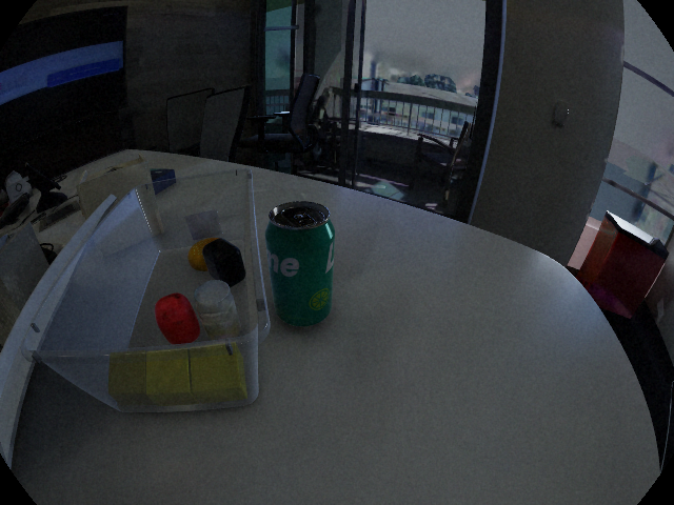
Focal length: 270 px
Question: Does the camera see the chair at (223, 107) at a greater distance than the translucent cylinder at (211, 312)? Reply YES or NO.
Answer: YES

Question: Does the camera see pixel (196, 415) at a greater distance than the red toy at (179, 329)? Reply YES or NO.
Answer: NO

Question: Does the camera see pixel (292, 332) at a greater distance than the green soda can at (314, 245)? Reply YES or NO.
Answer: YES

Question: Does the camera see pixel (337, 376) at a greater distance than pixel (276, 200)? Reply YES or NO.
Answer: NO

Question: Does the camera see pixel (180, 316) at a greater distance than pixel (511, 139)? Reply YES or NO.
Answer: NO

